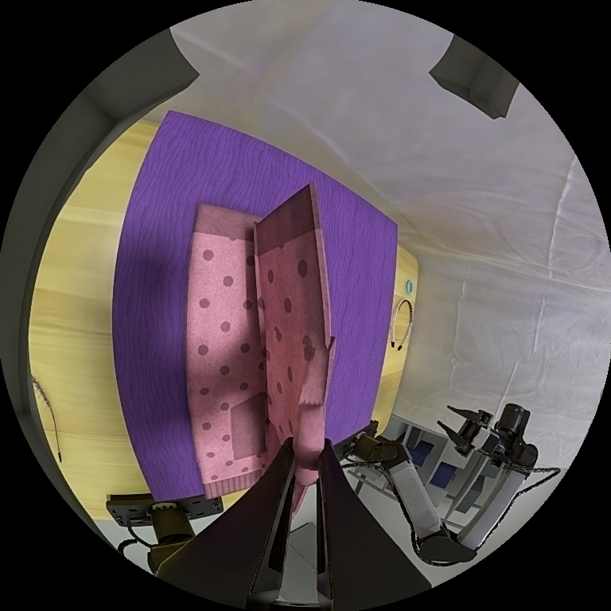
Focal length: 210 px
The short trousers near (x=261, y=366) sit 0.181 m from the camera.
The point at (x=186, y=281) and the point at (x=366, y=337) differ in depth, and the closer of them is the point at (x=186, y=281).
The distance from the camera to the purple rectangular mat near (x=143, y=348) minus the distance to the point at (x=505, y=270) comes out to -0.245 m.
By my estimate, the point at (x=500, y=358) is 0.397 m from the camera.
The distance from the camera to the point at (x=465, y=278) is 0.499 m.
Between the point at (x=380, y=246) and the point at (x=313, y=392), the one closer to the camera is the point at (x=313, y=392).
